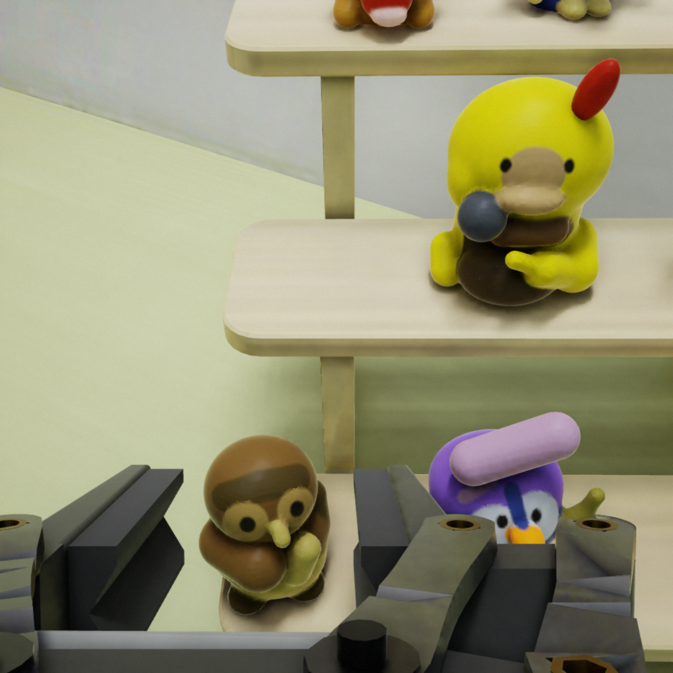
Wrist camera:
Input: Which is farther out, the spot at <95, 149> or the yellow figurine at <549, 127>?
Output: the spot at <95, 149>
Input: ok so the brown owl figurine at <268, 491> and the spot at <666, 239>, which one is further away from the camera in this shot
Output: the spot at <666, 239>
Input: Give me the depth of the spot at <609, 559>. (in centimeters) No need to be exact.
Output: 10 centimeters
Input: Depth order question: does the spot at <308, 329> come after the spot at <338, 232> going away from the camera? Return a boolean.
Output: false
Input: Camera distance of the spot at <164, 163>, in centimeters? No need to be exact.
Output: 45 centimeters
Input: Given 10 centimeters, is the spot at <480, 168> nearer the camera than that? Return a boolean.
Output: false
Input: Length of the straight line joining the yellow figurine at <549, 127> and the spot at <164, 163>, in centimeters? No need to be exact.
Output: 31 centimeters
